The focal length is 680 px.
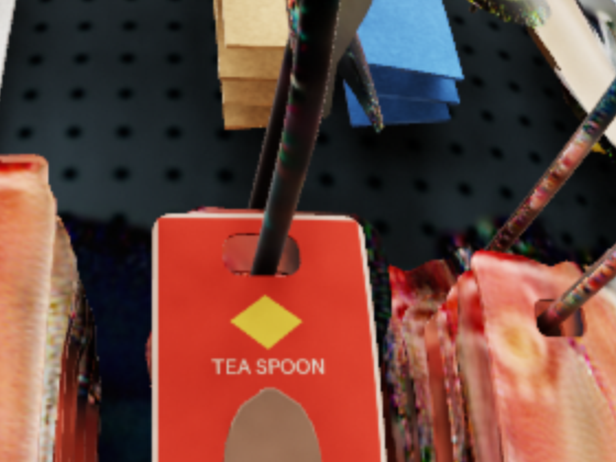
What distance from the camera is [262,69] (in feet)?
1.14

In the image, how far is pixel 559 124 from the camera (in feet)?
1.55

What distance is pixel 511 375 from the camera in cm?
15.6

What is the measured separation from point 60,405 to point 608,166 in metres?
0.44

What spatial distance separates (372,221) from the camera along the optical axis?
1.313 feet

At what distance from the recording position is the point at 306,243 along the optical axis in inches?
5.55

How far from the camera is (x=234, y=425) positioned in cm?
11.9

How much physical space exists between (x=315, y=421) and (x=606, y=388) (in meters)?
0.08

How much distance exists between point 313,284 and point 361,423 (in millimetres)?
29

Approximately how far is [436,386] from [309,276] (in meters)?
0.08

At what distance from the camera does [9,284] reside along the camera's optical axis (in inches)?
4.31

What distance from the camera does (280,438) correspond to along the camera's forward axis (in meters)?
0.12

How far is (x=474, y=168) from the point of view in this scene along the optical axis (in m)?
0.43

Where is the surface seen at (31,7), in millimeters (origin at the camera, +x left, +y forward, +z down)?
(183, 432, -161)

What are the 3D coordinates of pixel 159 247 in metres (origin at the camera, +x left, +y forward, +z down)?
(0.030, 0.134, 0.003)

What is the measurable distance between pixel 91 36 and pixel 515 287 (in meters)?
0.35

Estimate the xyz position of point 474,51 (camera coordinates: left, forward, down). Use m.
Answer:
(-0.125, 0.487, -0.132)

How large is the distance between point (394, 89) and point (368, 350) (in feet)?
0.90
